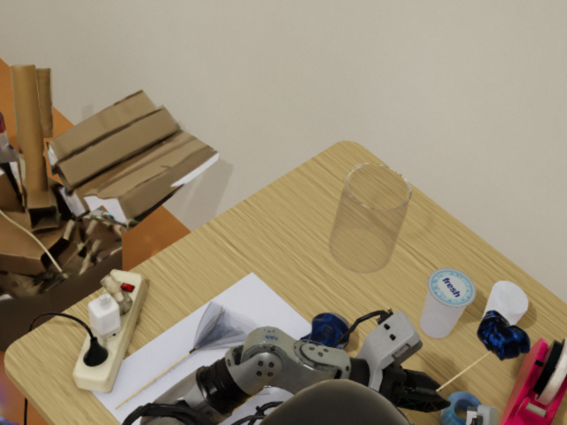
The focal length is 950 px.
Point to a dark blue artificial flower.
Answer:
(504, 342)

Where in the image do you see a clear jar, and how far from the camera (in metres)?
[371, 204], 1.506 metres

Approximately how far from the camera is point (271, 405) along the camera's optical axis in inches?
42.19

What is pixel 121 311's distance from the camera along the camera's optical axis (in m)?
1.33

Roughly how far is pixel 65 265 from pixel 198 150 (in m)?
0.36

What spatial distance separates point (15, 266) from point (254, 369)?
1.04 m

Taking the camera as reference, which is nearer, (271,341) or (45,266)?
(271,341)

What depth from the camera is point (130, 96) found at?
209.0 cm

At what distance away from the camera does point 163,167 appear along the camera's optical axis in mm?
1975

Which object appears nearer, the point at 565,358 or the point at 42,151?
the point at 565,358

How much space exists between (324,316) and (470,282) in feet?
0.72

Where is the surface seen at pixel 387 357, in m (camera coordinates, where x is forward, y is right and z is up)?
(1.055, 0.116, -0.161)

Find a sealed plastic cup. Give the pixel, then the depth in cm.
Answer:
[440,297], 134.4 cm

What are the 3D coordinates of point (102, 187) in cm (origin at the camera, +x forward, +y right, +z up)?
(199.1, -37.9, 5.3)

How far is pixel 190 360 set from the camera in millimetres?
1331

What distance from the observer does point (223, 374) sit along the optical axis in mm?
1058

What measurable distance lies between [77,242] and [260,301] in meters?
0.71

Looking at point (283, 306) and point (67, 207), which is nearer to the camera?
point (283, 306)

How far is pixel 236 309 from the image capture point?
1400 millimetres

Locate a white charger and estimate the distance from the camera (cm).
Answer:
(102, 324), 127.1 cm

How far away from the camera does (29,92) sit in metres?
1.99
